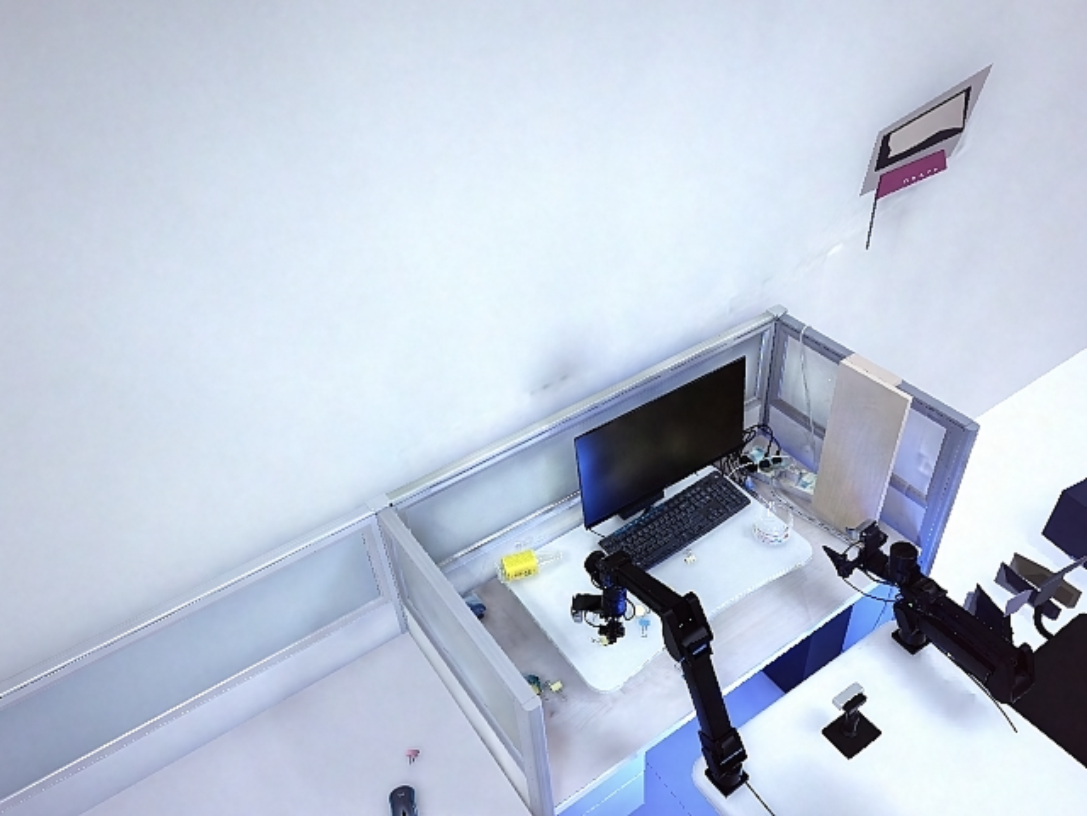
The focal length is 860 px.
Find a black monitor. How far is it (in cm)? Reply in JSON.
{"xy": [630, 439], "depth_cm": 221.6}
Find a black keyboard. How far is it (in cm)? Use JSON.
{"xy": [717, 493], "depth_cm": 244.1}
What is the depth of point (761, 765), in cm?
189.8
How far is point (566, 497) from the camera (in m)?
2.364
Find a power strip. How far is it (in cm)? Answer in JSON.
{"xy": [802, 483], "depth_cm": 252.6}
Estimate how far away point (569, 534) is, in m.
2.394
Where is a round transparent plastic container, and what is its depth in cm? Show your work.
Location: (773, 531)
Opposite edges: (772, 501), (772, 545)
Apparent size = 545 - 501 = 44 px
Real size ≈ 12.5 cm
Depth = focal length × real size / apparent size = 860 × 12.5 / 44 = 244.3 cm
